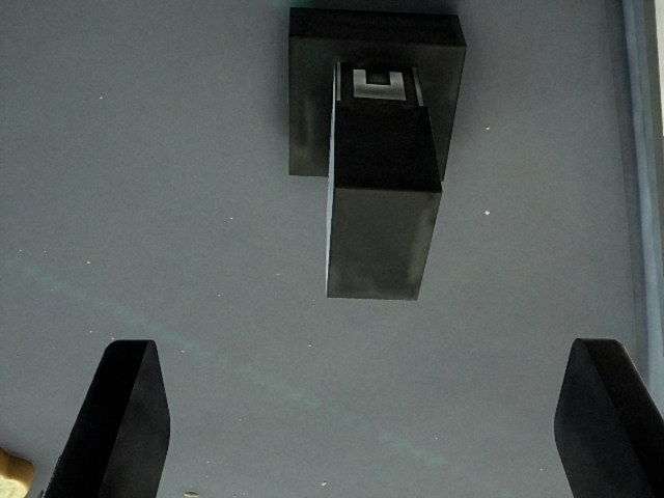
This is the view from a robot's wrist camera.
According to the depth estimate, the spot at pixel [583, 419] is 10cm from the camera.
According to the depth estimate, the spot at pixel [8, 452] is 33cm from the camera.
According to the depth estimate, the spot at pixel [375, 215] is 14cm from the camera.
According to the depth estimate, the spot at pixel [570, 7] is 17cm from the camera.
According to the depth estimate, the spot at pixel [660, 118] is 17cm from the camera.
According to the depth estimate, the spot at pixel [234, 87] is 19cm from the camera.
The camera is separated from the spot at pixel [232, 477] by 35cm.
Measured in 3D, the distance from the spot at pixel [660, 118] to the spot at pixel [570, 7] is 3cm.
